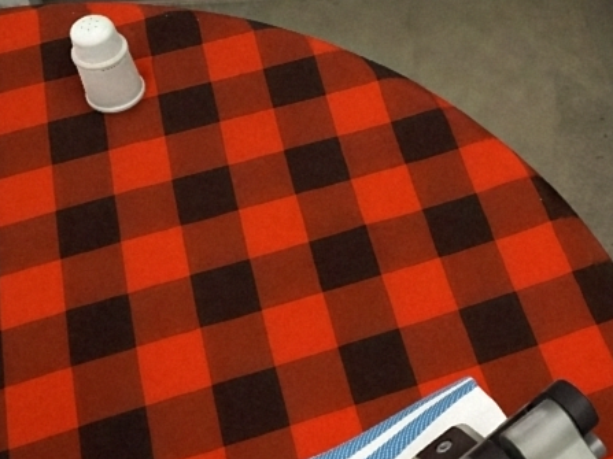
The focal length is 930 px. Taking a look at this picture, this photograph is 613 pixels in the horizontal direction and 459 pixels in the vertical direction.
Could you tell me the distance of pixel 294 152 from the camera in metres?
0.69

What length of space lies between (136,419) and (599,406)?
0.28 meters

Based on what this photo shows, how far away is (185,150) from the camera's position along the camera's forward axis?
2.290 feet

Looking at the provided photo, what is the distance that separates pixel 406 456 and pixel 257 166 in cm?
41.6

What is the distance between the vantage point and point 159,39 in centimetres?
75.7

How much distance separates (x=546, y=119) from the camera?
156.4 centimetres

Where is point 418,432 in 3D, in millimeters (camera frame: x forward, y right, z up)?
(292, 36, -63)

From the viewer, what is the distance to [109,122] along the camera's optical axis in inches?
28.33

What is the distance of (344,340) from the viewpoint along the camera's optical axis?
60.5 centimetres

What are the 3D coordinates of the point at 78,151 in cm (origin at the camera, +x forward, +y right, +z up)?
(70.9, -16.2, 5.8)

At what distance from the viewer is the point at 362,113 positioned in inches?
27.37

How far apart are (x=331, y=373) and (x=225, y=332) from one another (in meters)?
0.07

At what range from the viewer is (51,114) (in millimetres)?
730

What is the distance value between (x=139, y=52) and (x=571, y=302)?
389mm
